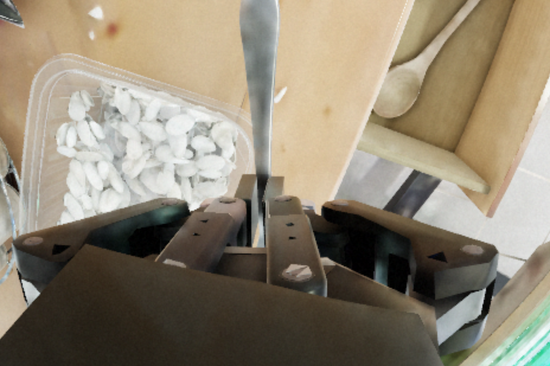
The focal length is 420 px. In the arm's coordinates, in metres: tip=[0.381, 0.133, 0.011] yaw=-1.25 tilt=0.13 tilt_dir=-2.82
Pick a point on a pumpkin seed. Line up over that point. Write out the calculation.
Pumpkin seed: at (183, 145)
Spot straight below the gripper: (268, 166)
Gap right in the picture ≈ -0.051 m
Gap up in the picture ≈ 0.004 m
Picture right, in the arm's axes = (cos(yaw), sin(yaw)) = (cos(-1.25), sin(-1.25)) = (0.315, -0.949)
Picture up, in the arm's axes = (-sin(yaw), cos(yaw)) = (0.949, 0.315)
Move = gap right · picture right + gap up · picture up = -0.051 · (0.315, -0.949) + 0.004 · (0.949, 0.315) = (-0.012, 0.050) m
Goal = tip + move = (0.381, 0.133) + (-0.012, 0.050) = (0.369, 0.183) m
Length of the move = √((-0.012)² + 0.050²) = 0.051 m
Lined up before moving (within 0.02 m)? 0.051 ≥ 0.02, so no
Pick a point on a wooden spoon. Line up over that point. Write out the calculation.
Wooden spoon: at (402, 98)
Spot straight below the gripper: (268, 166)
Gap right in the picture ≈ 0.158 m
Gap up in the picture ≈ -0.024 m (as if seen from straight overhead; perspective puts the point's pixel above the landing spot)
Picture right, in the arm's axes = (cos(yaw), sin(yaw)) = (cos(-1.25), sin(-1.25)) = (0.315, -0.949)
Picture up, in the arm's axes = (-sin(yaw), cos(yaw)) = (0.949, 0.315)
Move = gap right · picture right + gap up · picture up = 0.158 · (0.315, -0.949) + (-0.024) · (0.949, 0.315) = (0.027, -0.158) m
Goal = tip + move = (0.381, 0.133) + (0.027, -0.158) = (0.408, -0.025) m
Length of the move = √(0.027² + (-0.158)²) = 0.160 m
Lined up before moving (within 0.02 m)? 0.160 ≥ 0.02, so no
